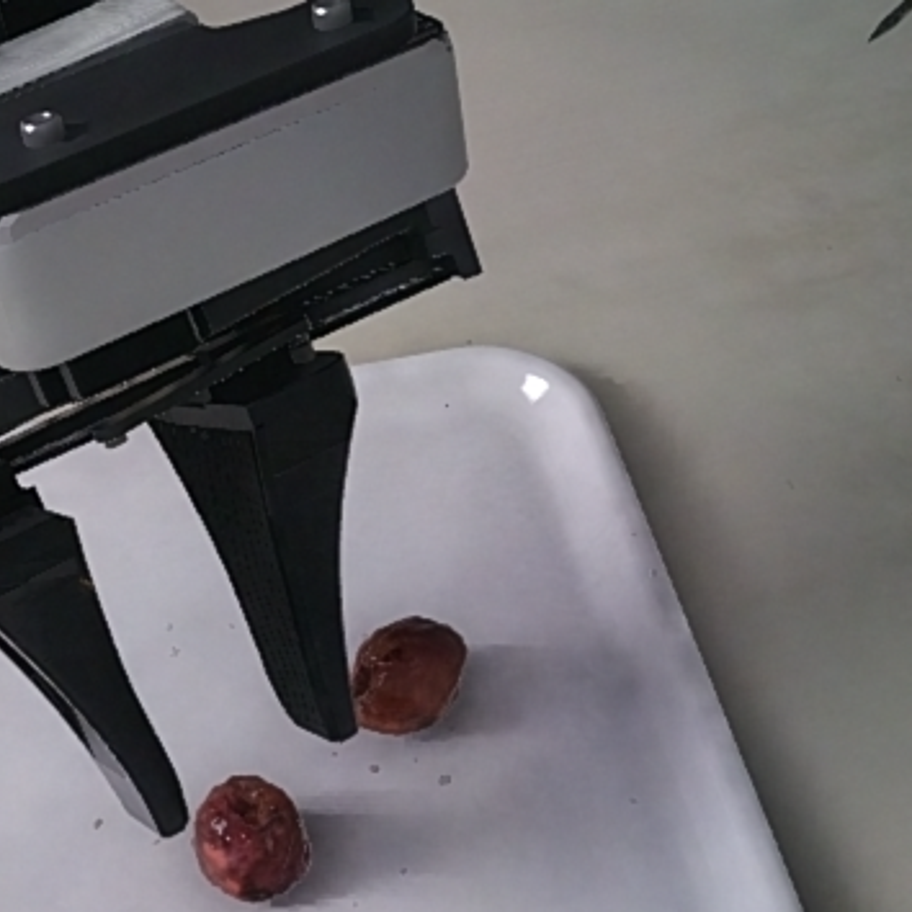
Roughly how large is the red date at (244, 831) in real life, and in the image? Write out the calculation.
True size ≈ 2.6 cm
Edge pixels: (224, 782), (272, 896)
Apparent size = √((272 − 224)² + (896 − 782)²) = 124 px
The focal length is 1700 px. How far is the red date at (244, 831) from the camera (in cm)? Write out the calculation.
Depth = focal length × true size ÷ apparent size = 1700 × 2.6 ÷ 124 = 35.6 cm
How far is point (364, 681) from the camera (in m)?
0.384
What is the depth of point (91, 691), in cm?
30.8
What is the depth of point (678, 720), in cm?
38.0
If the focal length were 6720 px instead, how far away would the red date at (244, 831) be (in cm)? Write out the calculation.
Depth = focal length × true size ÷ apparent size = 6720 × 2.6 ÷ 124 = 140.9 cm
